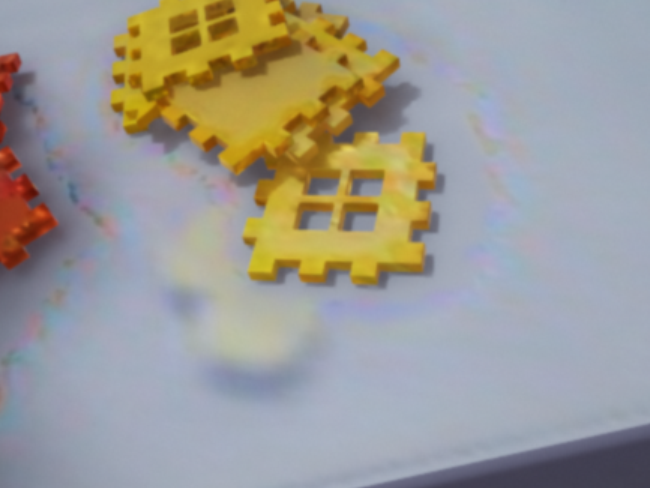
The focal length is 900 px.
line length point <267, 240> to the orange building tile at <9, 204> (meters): 0.08
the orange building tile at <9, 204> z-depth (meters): 0.27
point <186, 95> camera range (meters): 0.27
